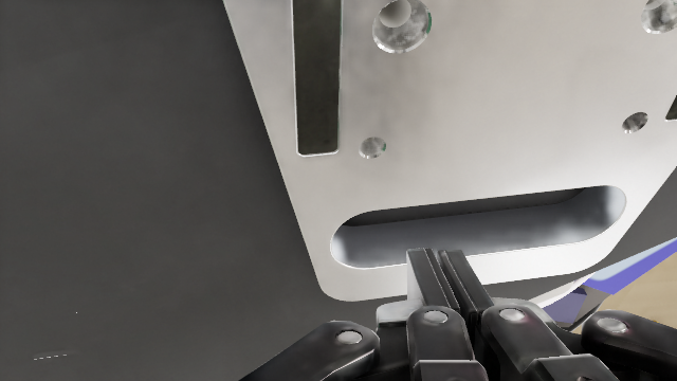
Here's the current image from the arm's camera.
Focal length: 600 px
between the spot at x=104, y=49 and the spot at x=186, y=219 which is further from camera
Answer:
the spot at x=186, y=219
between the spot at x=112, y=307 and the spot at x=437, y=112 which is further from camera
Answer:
the spot at x=112, y=307
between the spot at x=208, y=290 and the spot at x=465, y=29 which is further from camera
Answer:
the spot at x=208, y=290
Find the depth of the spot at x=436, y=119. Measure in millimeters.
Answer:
167mm
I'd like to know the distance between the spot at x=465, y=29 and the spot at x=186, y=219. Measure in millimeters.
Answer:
114mm
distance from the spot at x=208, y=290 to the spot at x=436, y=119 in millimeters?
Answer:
120mm
